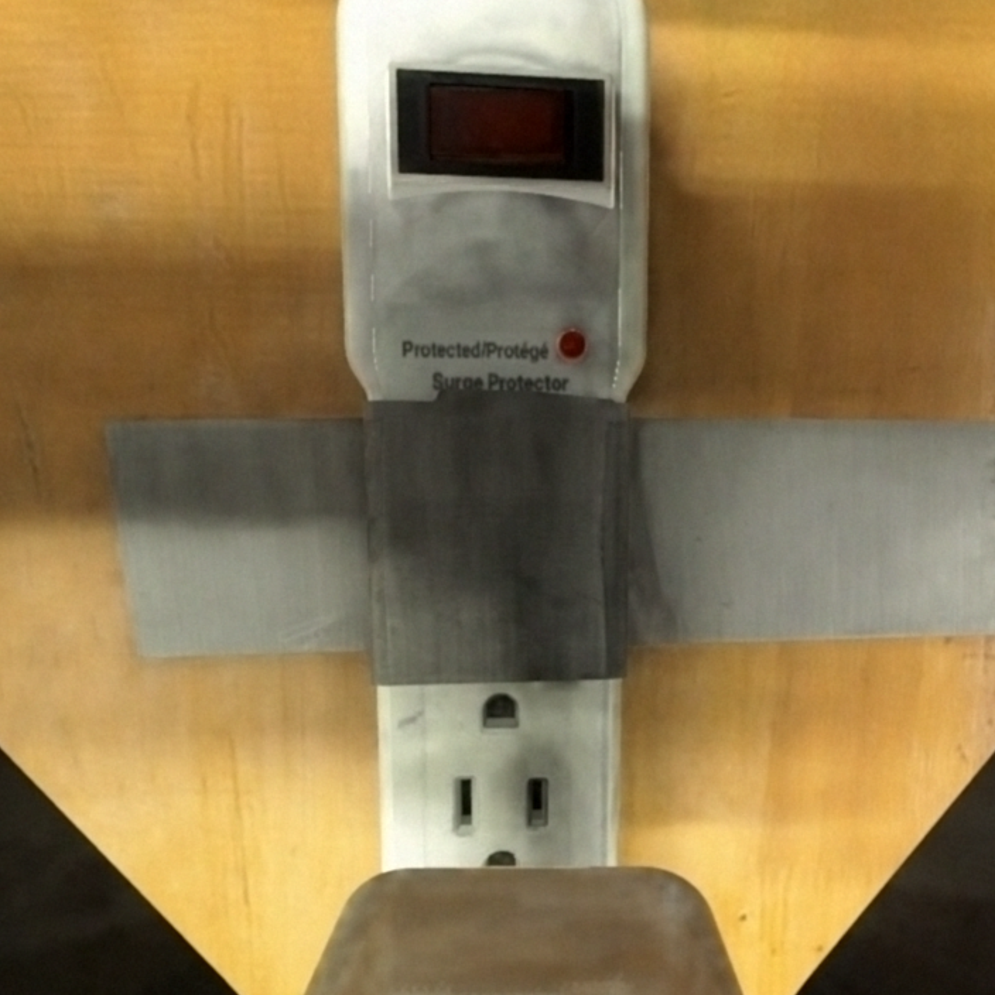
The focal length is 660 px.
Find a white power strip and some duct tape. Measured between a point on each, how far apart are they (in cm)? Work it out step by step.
White power strip: pixel (498, 0), depth ≈ 9.7 cm
Duct tape: pixel (462, 560), depth ≈ 10.9 cm
Gap in the image plane ≈ 8.3 cm
Depth gap = 10.9 - 9.7 = 1.2 cm
Straight-line distance = √(gap in the image plane² + depth gap²) = √(8.3² + 1.2²) = 8.4 cm
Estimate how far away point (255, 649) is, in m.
0.135
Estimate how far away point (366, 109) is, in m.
0.103
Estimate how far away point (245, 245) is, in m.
0.129
